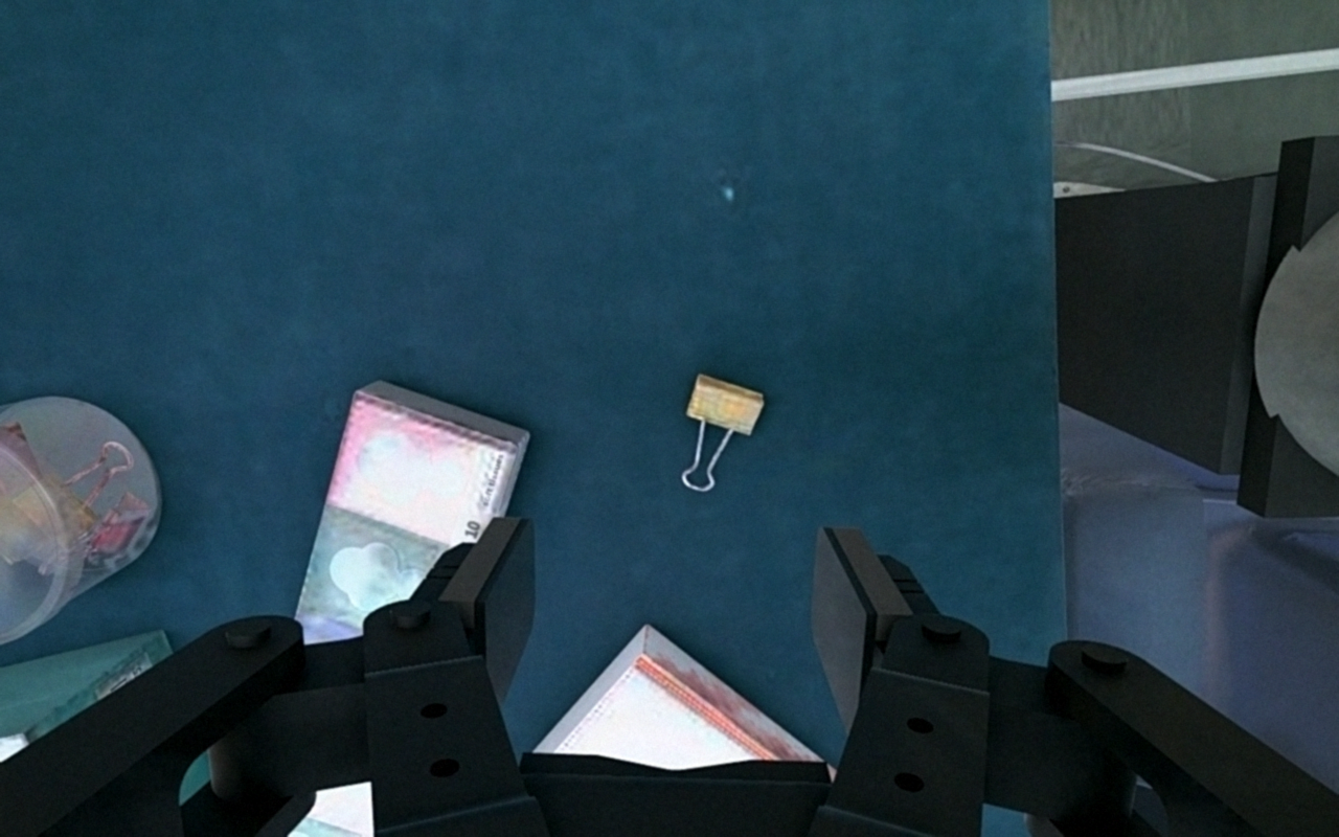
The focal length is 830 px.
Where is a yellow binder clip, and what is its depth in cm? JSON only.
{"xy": [712, 407], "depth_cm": 39.2}
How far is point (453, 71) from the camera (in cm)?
37.2
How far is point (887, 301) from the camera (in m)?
0.390
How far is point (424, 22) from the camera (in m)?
0.368
